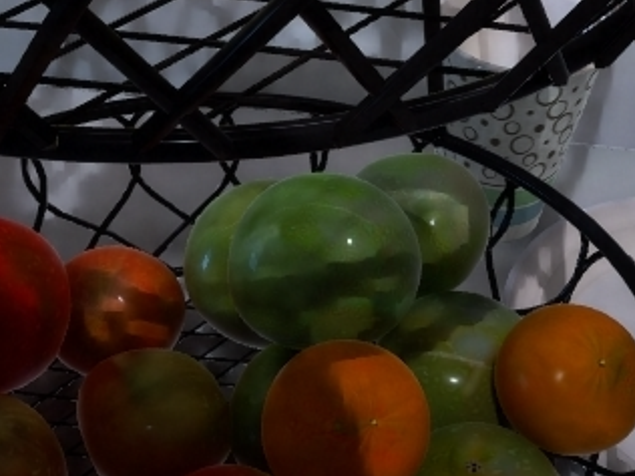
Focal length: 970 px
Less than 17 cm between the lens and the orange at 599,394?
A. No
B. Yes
A
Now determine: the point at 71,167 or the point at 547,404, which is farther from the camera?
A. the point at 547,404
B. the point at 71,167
B
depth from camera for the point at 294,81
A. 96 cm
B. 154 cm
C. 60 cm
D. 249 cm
C
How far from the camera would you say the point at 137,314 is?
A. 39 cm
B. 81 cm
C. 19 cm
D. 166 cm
A
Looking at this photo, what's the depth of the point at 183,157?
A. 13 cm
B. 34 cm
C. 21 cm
A
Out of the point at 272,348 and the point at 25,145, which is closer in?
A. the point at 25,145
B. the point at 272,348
A
